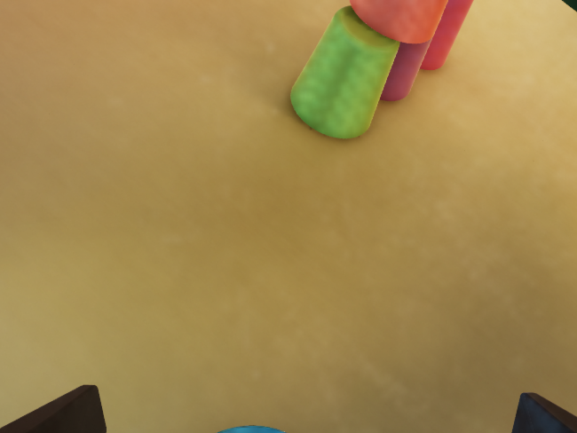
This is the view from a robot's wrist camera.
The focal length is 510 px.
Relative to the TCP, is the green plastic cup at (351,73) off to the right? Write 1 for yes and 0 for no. 1
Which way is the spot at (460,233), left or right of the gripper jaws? right
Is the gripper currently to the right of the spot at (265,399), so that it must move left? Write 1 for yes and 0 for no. 1
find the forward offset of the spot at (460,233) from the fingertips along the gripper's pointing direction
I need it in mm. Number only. 307
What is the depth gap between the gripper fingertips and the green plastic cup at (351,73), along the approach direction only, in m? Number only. 0.326
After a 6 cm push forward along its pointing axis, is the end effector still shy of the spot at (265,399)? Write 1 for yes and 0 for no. 1
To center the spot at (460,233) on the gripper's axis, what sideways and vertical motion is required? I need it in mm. right: 120, down: 89
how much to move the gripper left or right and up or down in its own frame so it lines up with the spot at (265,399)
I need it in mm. left: 28, down: 128
